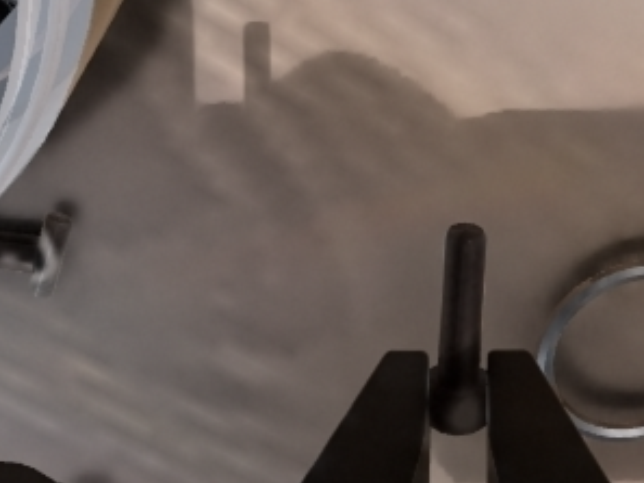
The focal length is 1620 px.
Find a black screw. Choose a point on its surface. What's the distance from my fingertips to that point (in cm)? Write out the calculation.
Where the fingertips would meet: at (450, 389), depth ≈ 15.8 cm
Black screw: at (454, 371), depth ≈ 15.1 cm
Forward = object depth - fingertip depth = 15.1 - 15.8 = -0.7 cm
Right of the fingertips ≈ 0.1 cm
Down from the fingertips ≈ -0.3 cm
Straight-line distance = √(forward² + right² + down²) = √((-0.7)² + 0.1² + (-0.3)²) = 0.8 cm
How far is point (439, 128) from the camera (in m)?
0.26
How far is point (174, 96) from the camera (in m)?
0.25
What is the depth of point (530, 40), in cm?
25.5
